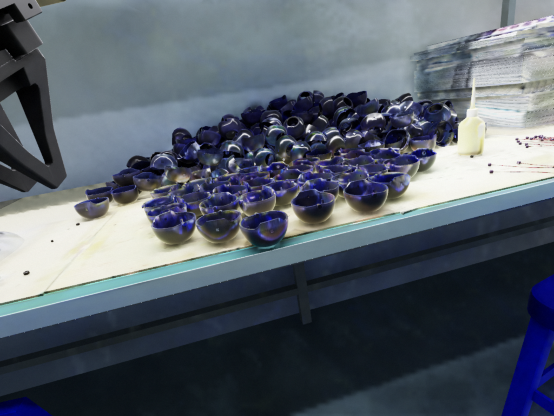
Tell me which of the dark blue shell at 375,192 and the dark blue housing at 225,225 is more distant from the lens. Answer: the dark blue shell
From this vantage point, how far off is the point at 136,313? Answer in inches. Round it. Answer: approx. 48 inches
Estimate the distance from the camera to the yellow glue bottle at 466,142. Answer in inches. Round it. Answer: approx. 27 inches
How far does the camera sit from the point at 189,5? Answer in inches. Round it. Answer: approx. 38 inches
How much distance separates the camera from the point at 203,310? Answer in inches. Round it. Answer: approx. 48 inches
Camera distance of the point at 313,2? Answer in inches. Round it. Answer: approx. 41 inches
